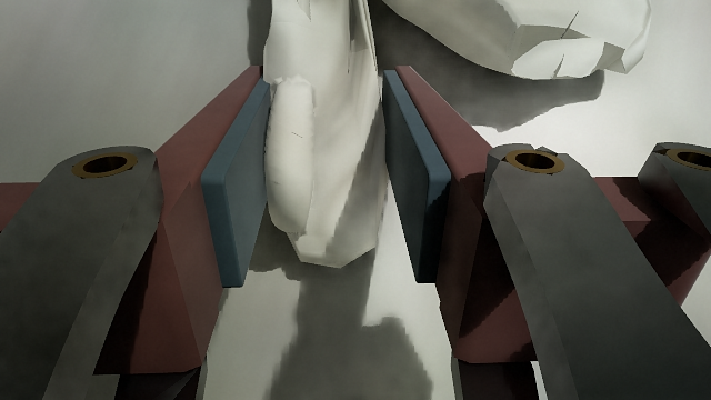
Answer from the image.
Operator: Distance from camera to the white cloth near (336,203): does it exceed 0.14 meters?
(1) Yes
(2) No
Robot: (2)
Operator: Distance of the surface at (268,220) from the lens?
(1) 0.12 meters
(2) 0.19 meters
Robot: (1)
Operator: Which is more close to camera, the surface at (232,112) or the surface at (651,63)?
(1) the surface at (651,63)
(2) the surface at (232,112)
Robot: (2)
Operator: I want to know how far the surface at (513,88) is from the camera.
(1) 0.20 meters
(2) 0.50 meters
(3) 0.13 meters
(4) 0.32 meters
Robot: (3)
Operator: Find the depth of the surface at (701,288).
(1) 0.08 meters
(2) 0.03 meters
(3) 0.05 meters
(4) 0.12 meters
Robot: (4)
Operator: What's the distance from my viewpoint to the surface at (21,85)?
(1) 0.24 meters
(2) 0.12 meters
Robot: (2)
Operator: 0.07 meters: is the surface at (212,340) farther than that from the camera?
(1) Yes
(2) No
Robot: (1)
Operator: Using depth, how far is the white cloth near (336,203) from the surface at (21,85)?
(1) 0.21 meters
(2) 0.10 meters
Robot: (2)
